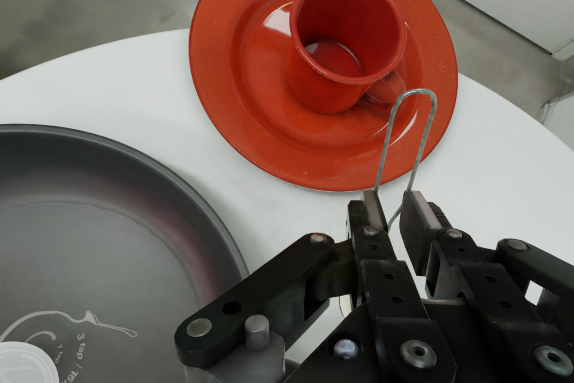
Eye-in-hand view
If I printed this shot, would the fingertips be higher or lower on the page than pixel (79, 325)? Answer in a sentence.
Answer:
In the shot, the fingertips appear higher than pixel (79, 325).
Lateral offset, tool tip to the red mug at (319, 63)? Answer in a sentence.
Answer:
Relative to the jaws, the side-to-side position of the red mug at (319, 63) is 36 mm to the left.
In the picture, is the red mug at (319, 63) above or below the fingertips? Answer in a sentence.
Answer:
In the picture, the red mug at (319, 63) is above the fingertips.
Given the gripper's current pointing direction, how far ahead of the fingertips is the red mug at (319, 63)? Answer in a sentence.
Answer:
The remaining forward travel before the fingers are even with the red mug at (319, 63) is 215 mm.
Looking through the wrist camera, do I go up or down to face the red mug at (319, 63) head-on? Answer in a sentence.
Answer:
Going by the hand-eye camera, the hand must shift toward the red mug at (319, 63) up.
